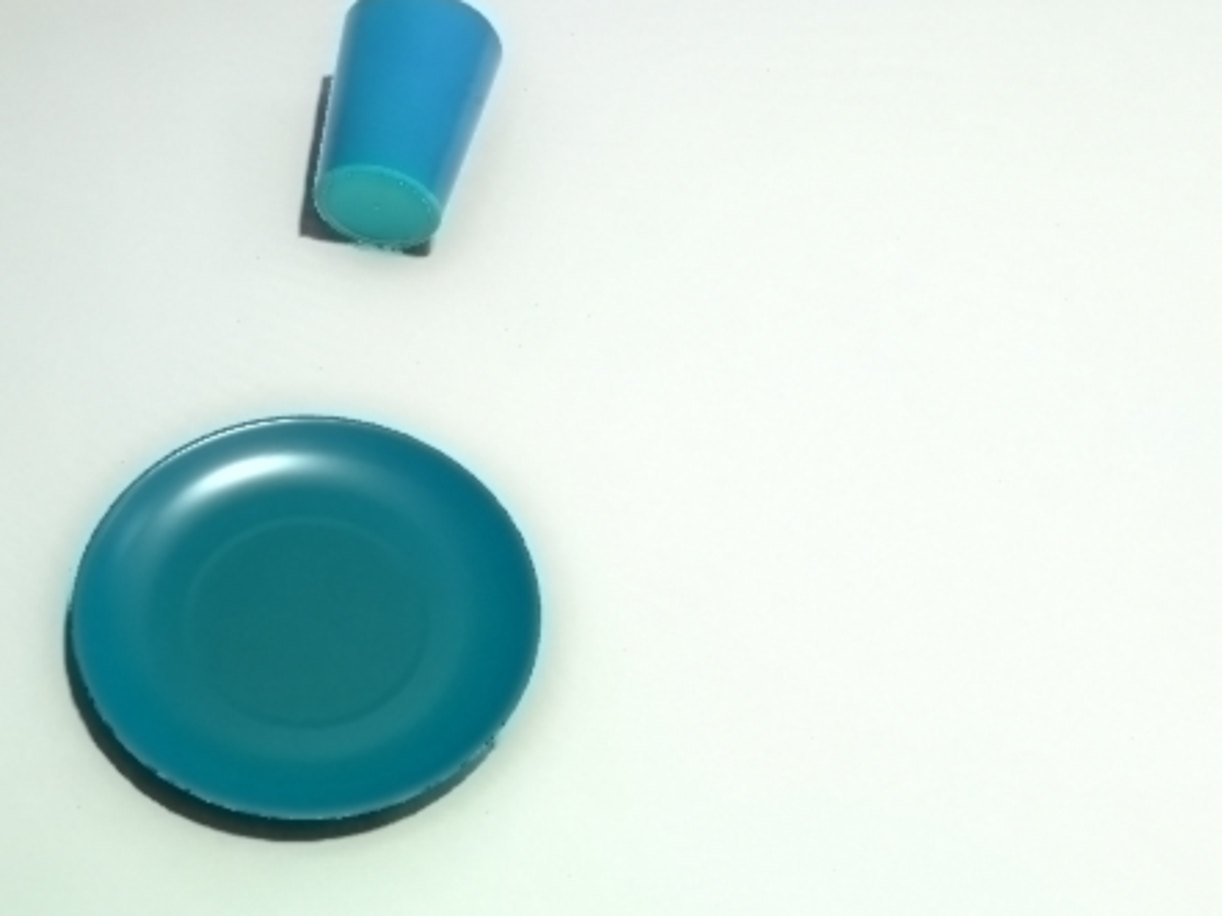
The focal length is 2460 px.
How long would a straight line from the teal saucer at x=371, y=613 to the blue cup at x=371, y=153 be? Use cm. 11
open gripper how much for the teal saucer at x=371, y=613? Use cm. 10
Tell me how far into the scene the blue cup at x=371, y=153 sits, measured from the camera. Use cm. 57
